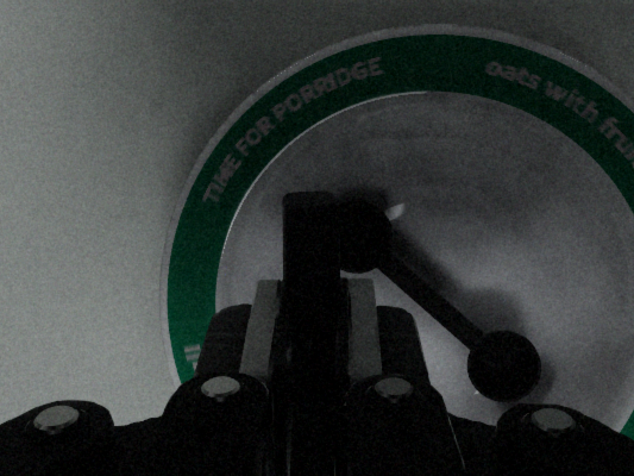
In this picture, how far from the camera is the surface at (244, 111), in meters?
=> Close to 0.216 meters.
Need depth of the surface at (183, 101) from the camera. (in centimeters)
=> Maybe 27.0 centimeters.
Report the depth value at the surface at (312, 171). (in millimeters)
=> The camera is 231 millimeters from the surface at (312, 171).
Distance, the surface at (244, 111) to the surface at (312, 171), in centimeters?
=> Roughly 3.0 centimeters in a straight line.
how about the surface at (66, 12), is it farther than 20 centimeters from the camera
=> yep
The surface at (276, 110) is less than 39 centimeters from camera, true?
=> yep
